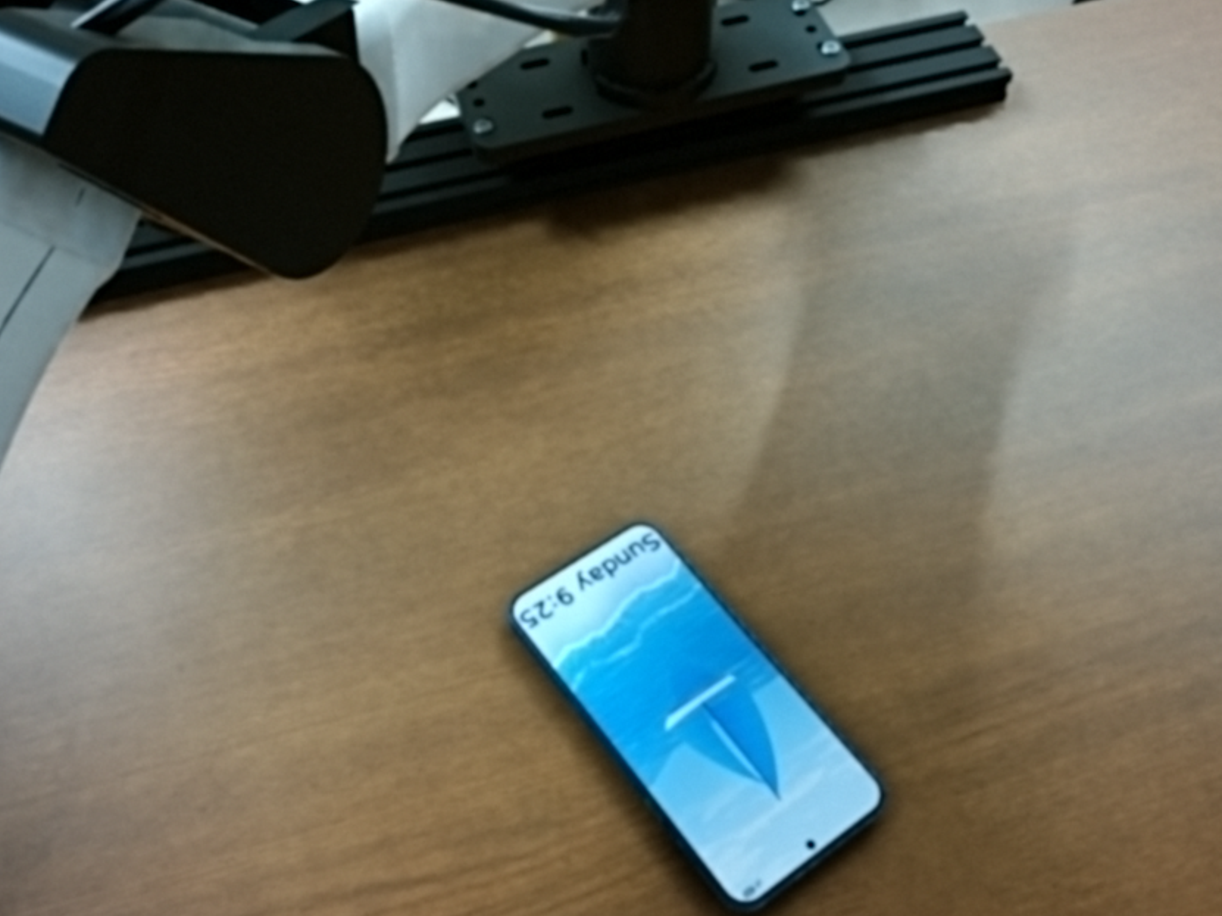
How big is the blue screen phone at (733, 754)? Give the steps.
Actual span ≈ 15.8 cm
Edge pixels: (579, 555), (817, 862)
Span in pixels = √((817 - 579)² + (862 - 555)²) = 388 px
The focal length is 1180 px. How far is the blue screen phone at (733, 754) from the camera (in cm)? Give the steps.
Depth = focal length × actual span / span in pixels = 1180 × 15.8 / 388 = 48.1 cm
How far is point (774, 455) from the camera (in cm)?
53.6
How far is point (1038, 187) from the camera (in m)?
0.627
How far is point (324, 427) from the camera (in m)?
0.544
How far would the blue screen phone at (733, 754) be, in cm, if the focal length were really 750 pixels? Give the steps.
Depth = focal length × actual span / span in pixels = 750 × 15.8 / 388 = 30.5 cm
